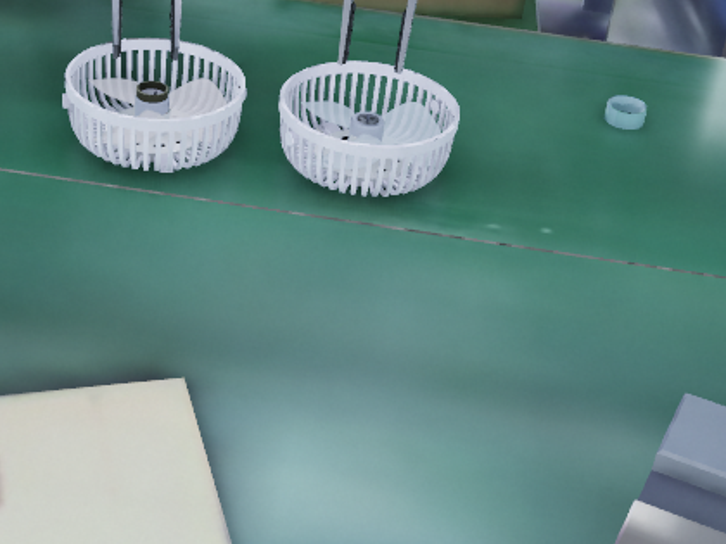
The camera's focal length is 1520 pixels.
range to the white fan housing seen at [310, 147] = 51.0 inches.
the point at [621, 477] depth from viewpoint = 41.6 inches.
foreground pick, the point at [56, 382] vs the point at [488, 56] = The point at [56, 382].
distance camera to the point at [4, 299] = 45.0 inches.
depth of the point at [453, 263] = 49.4 inches.
